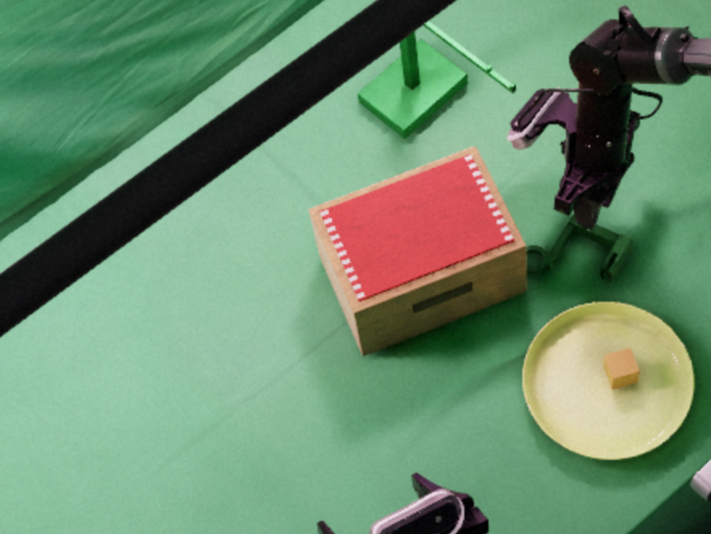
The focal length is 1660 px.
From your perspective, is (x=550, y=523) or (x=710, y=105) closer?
(x=550, y=523)

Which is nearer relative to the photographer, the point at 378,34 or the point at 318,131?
the point at 378,34

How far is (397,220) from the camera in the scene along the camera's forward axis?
1.798 metres

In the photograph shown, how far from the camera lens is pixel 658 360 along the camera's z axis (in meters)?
1.810

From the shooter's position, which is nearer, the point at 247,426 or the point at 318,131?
the point at 247,426

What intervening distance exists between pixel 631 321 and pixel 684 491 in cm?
19.6

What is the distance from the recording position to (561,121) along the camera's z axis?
5.792 feet

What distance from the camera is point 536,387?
1809 millimetres

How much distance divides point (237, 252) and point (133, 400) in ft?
0.700

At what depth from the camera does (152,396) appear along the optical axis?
1.853m

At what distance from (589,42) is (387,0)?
1.009 meters

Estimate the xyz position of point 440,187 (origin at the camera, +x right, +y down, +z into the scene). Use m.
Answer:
(0.094, -0.087, 1.812)

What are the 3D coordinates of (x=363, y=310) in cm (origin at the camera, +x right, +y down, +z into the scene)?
(0.9, 4.6, 175.7)

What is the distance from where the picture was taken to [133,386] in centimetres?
186.1

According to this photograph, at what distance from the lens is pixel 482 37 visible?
6.687 ft

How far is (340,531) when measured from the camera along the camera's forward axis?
69.20 inches

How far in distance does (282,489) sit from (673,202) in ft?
1.821
